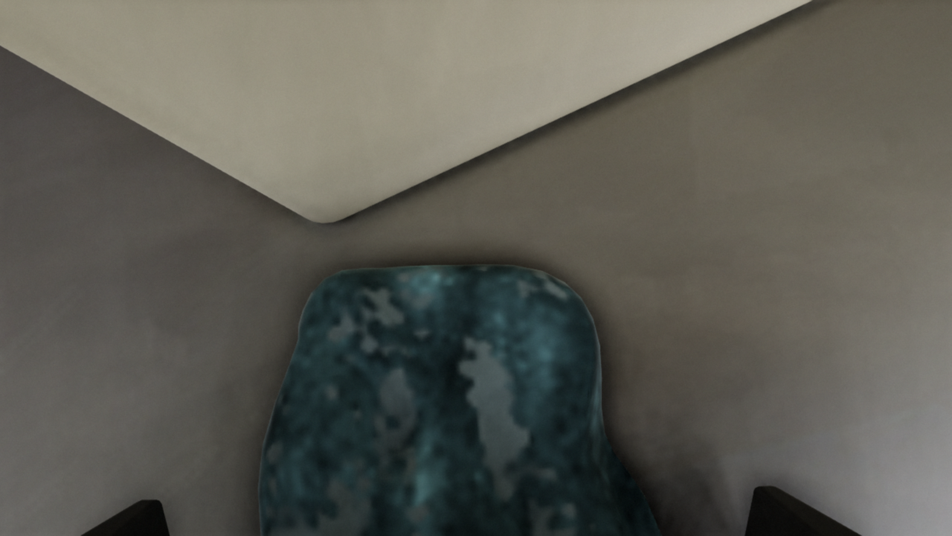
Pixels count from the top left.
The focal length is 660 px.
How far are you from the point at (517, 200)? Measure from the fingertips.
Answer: About 6 cm.
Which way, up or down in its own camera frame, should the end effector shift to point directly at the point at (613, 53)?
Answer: Up.
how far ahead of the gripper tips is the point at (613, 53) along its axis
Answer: About 4 cm.
